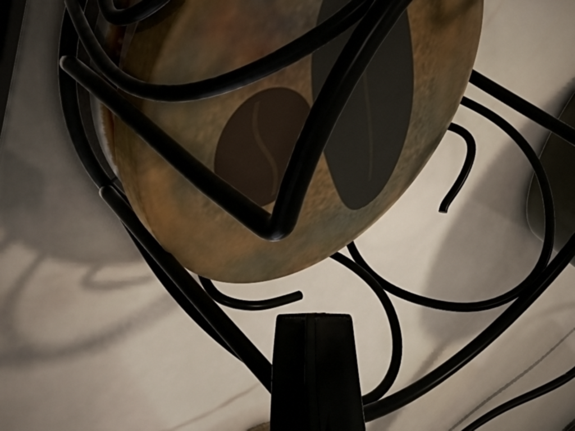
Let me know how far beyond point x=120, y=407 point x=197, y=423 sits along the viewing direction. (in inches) 1.5
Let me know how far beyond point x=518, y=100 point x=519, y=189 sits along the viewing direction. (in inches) 6.2
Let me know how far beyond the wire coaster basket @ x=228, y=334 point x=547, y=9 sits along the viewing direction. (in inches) 5.2
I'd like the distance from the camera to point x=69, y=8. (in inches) 4.9
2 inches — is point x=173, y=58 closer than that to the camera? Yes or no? No.
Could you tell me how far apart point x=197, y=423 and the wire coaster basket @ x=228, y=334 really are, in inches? 6.1
